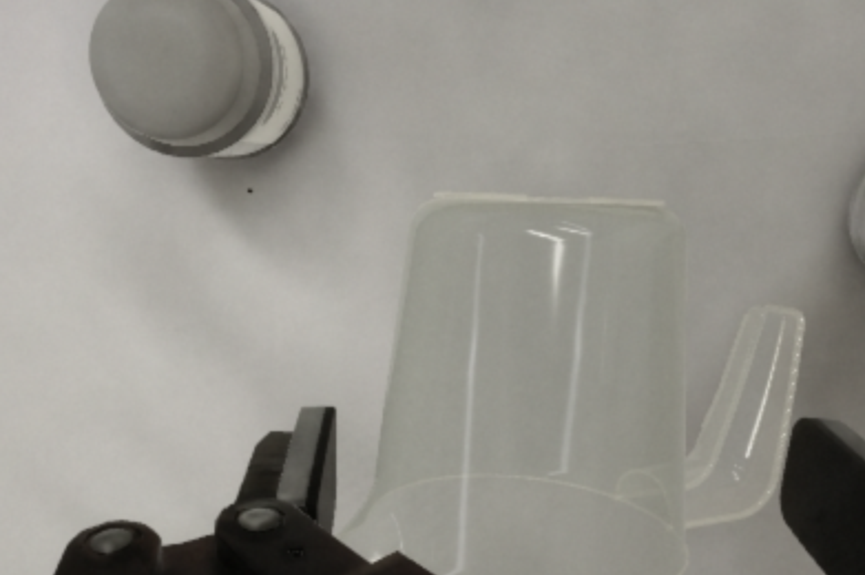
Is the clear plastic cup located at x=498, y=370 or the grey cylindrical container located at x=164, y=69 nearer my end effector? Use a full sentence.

For the clear plastic cup versus the grey cylindrical container located at x=164, y=69, the item nearer the tool tip is the clear plastic cup.

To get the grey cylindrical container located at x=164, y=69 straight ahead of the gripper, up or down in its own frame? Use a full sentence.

For pointing at the grey cylindrical container located at x=164, y=69, the required vertical shift in the tool frame is up.

